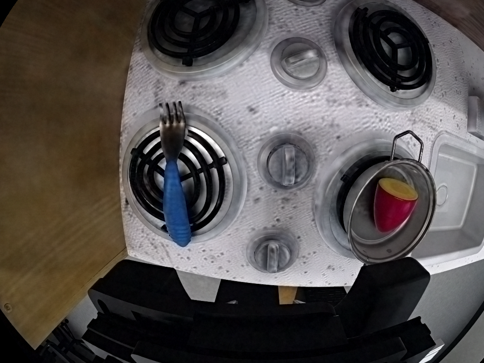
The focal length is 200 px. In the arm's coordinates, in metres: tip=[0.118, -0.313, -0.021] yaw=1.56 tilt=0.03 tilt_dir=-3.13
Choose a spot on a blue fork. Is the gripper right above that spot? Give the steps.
Blue fork: pixel (173, 141)
Where the gripper would land: (265, 263)
Offset right in the image ≈ -0.077 m
Offset up in the image ≈ 0.122 m
Image right, in the arm's axes = (cos(yaw), sin(yaw)) = (cos(1.56), sin(1.56)) = (0.011, 1.000)
Image up, in the arm's axes = (-sin(yaw), cos(yaw)) = (-1.000, 0.011)
Move = offset right * image right + offset up * image up = -0.077 * (0.011, 1.000) + 0.122 * (-1.000, 0.011) = (-0.123, -0.076) m
Goal = tip + move = (0.118, -0.313) + (-0.123, -0.076) = (-0.005, -0.389) m
Distance to move = sqrt((-0.123)^2 + (-0.076)^2) = 0.145 m
Lined up (within 0.02 m)? 0.145 >= 0.02, so no
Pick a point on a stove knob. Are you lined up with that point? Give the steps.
Stove knob: pixel (289, 167)
Where the gripper would land: (265, 263)
Offset right in the image ≈ 0.020 m
Offset up in the image ≈ 0.099 m
Image right, in the arm's axes = (cos(yaw), sin(yaw)) = (cos(1.56), sin(1.56)) = (0.011, 1.000)
Image up, in the arm's axes = (-sin(yaw), cos(yaw)) = (-1.000, 0.011)
Move = offset right * image right + offset up * image up = 0.020 * (0.011, 1.000) + 0.099 * (-1.000, 0.011) = (-0.099, 0.021) m
Goal = tip + move = (0.118, -0.313) + (-0.099, 0.021) = (0.019, -0.292) m
Distance to move = sqrt((-0.099)^2 + 0.021^2) = 0.101 m
Lined up (within 0.02 m)? 0.101 >= 0.02, so no
